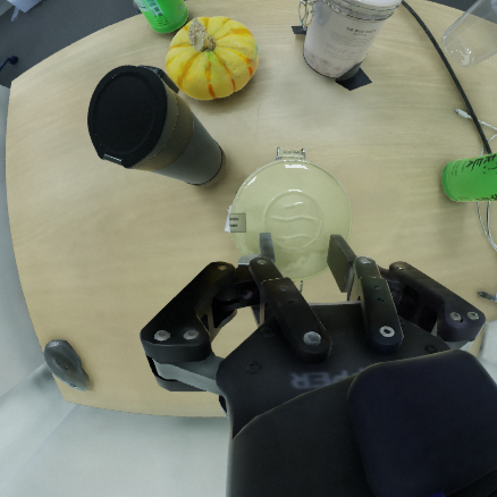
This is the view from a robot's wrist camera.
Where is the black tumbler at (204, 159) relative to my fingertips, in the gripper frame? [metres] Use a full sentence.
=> Measured from the fingertips in the gripper frame, the black tumbler at (204, 159) lies 0.08 metres to the left, 0.05 metres up and 0.09 metres forward.
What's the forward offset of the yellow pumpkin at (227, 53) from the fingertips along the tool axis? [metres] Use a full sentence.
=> Only counting the approach direction, the yellow pumpkin at (227, 53) is forward of the fingertip plane by 0.18 metres.
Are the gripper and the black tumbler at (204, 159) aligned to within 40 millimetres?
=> No.
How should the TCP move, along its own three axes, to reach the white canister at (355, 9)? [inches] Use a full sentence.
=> The fingertips will meet the white canister at (355, 9) after a gripper-frame move of 3 inches to the right, 8 inches up and 3 inches forward.
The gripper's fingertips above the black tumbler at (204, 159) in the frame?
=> No.
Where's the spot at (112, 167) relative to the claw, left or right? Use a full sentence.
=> In the photo, the spot at (112, 167) is found to the left of the gripper.
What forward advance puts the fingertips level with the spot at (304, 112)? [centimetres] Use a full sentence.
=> The gripper's remaining advance to be level with the spot at (304, 112) is 23 centimetres.
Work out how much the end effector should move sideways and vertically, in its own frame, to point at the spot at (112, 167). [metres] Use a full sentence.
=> The in-plane displacement from the gripper axis to the spot at (112, 167) amounts to 0.25 metres to the left and 0.03 metres up.
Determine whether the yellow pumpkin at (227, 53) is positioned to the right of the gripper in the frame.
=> No.
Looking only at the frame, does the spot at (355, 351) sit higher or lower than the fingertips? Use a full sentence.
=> In the frame, the spot at (355, 351) appears lower than the fingertips.
